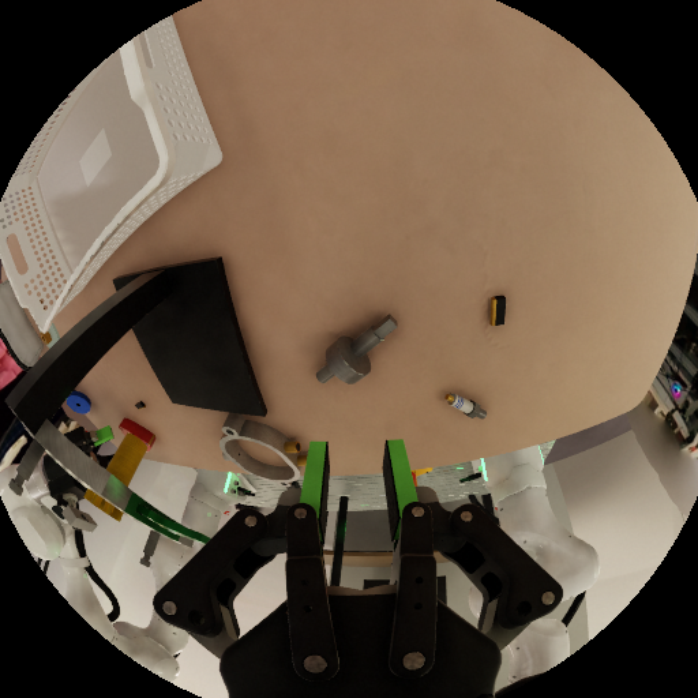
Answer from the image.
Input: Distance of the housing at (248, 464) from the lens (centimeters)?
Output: around 34.7cm
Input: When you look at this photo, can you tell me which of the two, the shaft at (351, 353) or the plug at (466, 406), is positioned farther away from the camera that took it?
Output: the plug
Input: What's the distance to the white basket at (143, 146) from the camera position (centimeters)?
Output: around 11.2cm
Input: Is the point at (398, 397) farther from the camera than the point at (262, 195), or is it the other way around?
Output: the point at (398, 397)
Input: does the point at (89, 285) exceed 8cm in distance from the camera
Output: yep
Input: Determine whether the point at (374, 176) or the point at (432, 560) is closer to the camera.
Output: the point at (432, 560)
